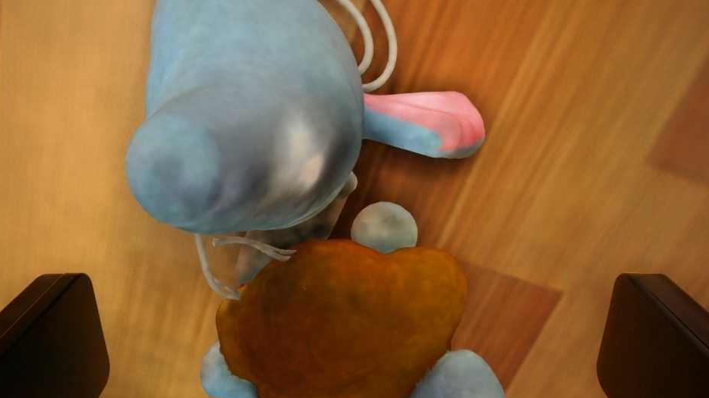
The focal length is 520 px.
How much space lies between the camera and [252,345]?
0.077 m

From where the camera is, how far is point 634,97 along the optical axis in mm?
96

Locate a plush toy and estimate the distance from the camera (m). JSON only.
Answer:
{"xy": [383, 333], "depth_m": 0.075}

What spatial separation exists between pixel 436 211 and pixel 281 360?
0.046 meters

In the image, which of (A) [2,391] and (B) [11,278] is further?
(B) [11,278]

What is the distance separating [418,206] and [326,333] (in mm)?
40

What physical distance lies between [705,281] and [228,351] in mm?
100

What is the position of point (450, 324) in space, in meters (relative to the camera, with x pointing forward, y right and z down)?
(0.079, 0.015, 0.019)

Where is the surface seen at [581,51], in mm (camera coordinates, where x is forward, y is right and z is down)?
(93, 41, -26)

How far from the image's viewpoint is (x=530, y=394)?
0.399 ft

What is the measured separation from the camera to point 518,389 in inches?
4.77

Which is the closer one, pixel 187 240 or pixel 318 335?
pixel 318 335

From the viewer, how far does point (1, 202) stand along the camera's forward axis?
0.103 m

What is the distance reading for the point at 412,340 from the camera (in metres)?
0.076

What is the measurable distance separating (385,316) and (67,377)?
47 millimetres

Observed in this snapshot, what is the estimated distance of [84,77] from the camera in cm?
9.4

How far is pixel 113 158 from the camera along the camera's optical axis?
0.327 ft
